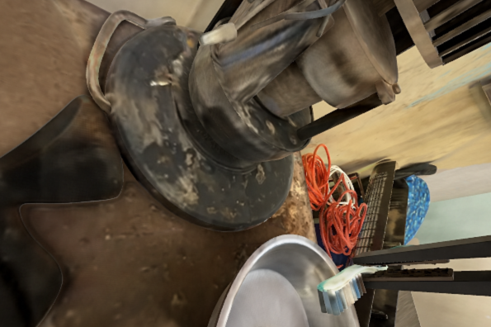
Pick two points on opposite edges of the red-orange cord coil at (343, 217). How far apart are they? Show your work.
Actual size ≈ 12.2 cm
Opposite edges: (320, 210), (362, 224)
Size in pixels = √((362 − 320)² + (224 − 210)²) = 44 px
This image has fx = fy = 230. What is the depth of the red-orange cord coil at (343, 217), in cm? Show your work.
Depth = focal length × actual size ÷ size in pixels = 230 × 12.2 ÷ 44 = 63.8 cm
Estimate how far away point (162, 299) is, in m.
0.180
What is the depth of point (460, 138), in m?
0.740
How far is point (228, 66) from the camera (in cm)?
16.3
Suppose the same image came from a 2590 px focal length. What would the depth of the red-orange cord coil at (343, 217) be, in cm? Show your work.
Depth = focal length × actual size ÷ size in pixels = 2590 × 12.2 ÷ 44 = 718.1 cm
